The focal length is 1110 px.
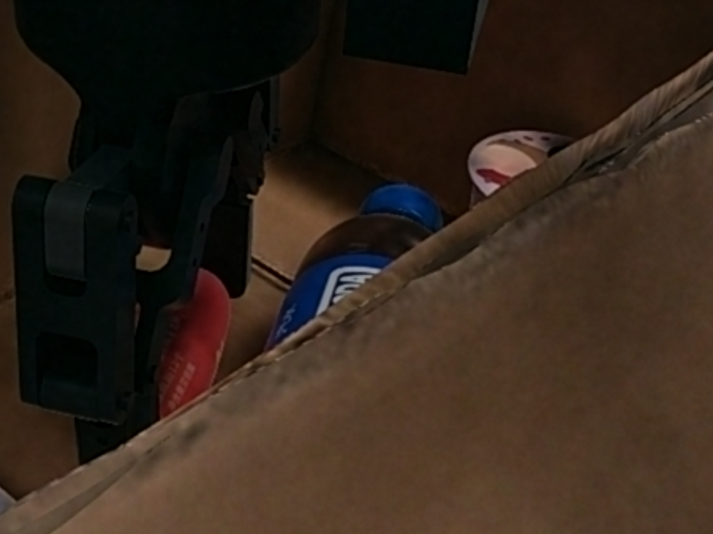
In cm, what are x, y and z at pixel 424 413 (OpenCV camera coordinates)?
(1.0, 2.2, 16.4)

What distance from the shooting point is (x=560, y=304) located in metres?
0.194

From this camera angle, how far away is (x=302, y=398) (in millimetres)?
143

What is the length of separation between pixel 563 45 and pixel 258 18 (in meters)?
0.191

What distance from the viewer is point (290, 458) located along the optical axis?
0.142m

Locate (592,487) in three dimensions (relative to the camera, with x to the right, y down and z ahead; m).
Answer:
(0.041, 0.039, 0.196)

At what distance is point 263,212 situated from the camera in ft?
1.476

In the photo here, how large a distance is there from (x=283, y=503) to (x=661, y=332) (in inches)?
4.37

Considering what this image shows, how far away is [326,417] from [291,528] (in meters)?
0.015

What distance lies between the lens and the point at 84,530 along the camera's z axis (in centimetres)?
11.8

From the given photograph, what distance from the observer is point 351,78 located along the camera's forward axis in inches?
18.68

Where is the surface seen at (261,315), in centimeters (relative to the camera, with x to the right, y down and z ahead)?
(-3.5, 1.8, 40.2)

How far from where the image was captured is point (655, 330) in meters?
0.224

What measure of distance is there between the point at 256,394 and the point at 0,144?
0.792 ft

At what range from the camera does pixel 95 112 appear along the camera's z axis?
0.832 ft

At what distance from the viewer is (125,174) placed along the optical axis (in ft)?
0.832
